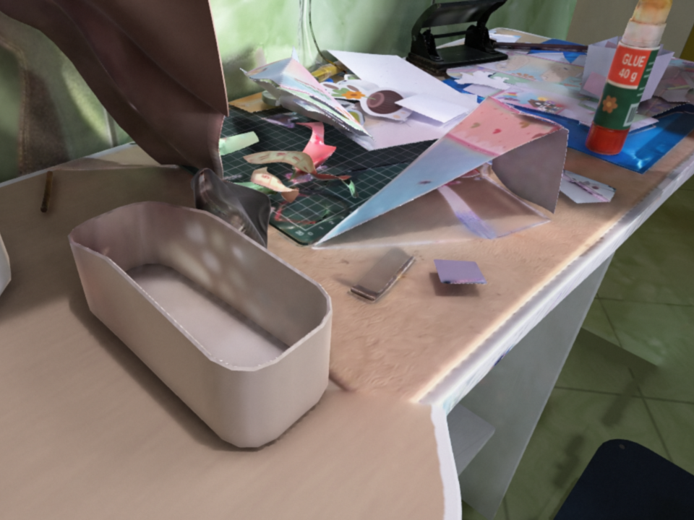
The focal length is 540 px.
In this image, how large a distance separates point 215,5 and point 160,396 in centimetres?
37.3

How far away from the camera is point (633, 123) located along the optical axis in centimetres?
54.2

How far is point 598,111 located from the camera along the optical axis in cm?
48.1

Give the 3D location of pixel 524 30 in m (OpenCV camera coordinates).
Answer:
(0.298, -0.388, 0.946)

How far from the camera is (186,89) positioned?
0.867ft

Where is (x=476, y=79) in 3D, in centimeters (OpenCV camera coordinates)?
(14.2, -20.0, 61.5)

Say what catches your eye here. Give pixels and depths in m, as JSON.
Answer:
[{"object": "black hole punch", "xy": [473, 53], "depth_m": 0.685}, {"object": "printed paper sheet", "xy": [534, 98], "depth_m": 0.583}, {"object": "open glue stick", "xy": [637, 49], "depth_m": 0.441}, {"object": "beige basket", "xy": [191, 278], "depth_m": 0.313}]

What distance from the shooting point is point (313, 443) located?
238 mm

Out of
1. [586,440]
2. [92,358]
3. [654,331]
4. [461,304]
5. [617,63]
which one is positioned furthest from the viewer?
[654,331]

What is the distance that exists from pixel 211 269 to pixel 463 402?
100.2 centimetres

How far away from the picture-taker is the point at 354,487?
8.76 inches

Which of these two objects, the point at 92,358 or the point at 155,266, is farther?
the point at 155,266

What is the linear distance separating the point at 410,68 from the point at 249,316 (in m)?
0.406

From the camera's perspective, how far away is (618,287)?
6.800 feet

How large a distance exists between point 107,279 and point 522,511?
1.346 meters

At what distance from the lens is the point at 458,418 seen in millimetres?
1169

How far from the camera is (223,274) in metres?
0.288

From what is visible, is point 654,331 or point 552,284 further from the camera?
point 654,331
